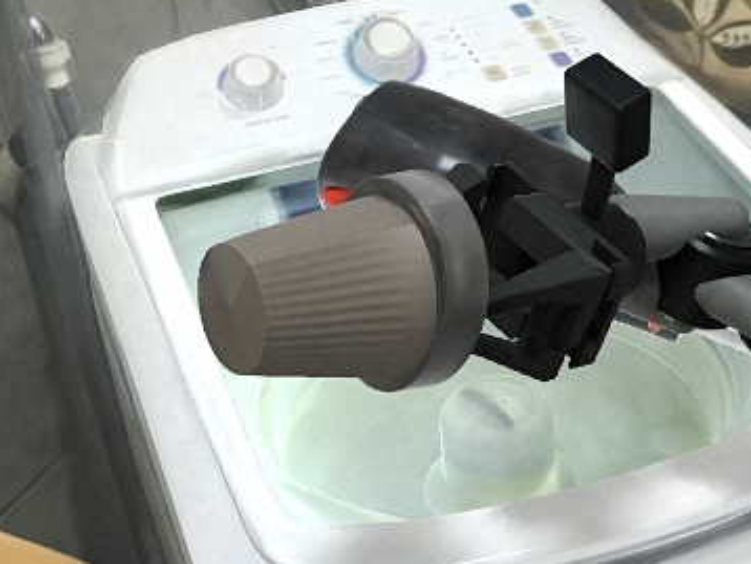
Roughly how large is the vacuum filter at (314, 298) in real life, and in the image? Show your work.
Physical size ≈ 12.9 cm
Edges: (201, 321), (488, 264)
Apparent size = √((488 − 201)² + (321 − 264)²) = 293 px
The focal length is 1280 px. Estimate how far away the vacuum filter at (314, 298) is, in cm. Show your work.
Distance from the camera = focal length × physical size / apparent size = 1280 × 12.9 / 293 = 56.4 cm
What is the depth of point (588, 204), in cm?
65.3
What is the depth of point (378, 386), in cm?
61.2
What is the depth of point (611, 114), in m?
0.592
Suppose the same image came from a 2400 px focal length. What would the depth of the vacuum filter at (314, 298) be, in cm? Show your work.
Distance from the camera = focal length × physical size / apparent size = 2400 × 12.9 / 293 = 105.7 cm
